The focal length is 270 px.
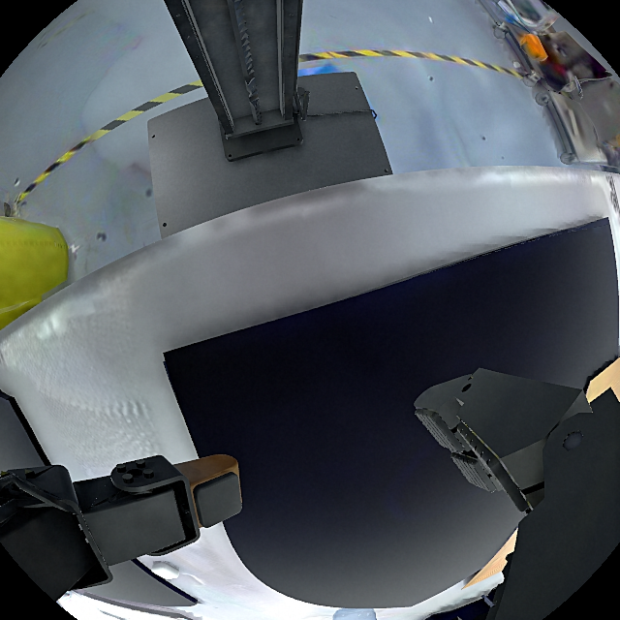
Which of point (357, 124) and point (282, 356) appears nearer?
point (282, 356)

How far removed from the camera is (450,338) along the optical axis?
0.475ft

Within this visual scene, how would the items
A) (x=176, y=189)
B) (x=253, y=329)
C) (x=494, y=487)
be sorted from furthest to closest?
1. (x=176, y=189)
2. (x=253, y=329)
3. (x=494, y=487)

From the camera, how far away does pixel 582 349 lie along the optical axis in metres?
0.16

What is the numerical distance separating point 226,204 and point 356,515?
55.8 cm

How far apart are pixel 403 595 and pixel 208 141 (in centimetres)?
91.1

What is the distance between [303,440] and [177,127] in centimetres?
67.4

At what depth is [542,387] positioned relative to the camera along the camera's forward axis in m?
0.04

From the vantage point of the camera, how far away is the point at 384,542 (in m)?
0.17

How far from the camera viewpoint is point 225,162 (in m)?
0.50

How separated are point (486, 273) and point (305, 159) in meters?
0.49

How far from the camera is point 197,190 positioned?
501mm

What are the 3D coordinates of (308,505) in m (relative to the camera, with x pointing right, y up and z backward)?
(-0.001, -0.141, -0.157)

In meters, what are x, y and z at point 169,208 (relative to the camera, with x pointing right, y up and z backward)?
(-0.309, 0.222, -0.501)

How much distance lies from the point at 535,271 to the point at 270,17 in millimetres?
409

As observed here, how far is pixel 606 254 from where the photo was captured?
15.1 cm

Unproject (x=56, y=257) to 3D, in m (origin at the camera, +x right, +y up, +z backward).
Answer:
(-1.068, 0.222, -0.749)

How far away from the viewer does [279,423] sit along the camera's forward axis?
0.14 meters

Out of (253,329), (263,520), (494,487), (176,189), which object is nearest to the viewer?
(494,487)

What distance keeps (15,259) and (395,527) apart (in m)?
1.25

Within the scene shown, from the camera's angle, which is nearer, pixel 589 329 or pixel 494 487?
pixel 494 487

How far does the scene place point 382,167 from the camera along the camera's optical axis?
20.57 inches
